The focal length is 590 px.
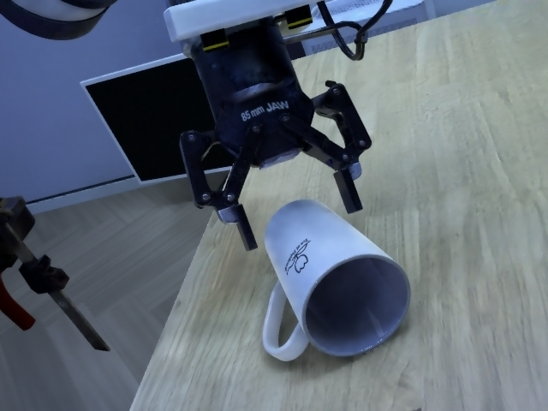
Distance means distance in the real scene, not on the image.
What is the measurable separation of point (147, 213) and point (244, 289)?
178.3cm

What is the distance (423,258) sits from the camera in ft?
1.652

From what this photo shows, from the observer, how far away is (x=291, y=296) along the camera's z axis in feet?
1.438

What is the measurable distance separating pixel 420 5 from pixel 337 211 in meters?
1.116

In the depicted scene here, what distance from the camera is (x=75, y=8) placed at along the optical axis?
454mm

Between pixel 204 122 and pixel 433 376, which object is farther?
pixel 204 122

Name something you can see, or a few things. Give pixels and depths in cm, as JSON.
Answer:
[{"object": "white mug", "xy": [357, 295], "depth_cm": 48.7}]

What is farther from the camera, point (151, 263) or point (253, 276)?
point (151, 263)

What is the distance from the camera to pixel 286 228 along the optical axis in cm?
48.5

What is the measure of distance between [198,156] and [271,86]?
0.078 m

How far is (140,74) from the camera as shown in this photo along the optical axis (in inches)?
73.09

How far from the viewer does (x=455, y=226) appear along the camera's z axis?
1.708 ft

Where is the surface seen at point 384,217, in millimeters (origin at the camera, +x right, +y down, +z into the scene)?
(106, 11, 568)

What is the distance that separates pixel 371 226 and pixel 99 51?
1.813 m

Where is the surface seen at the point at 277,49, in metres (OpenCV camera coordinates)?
(0.003, -0.121, 0.460)

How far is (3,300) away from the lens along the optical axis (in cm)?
76.7

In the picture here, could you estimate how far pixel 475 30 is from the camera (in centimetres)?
82.7

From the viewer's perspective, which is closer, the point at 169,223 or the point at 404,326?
the point at 404,326
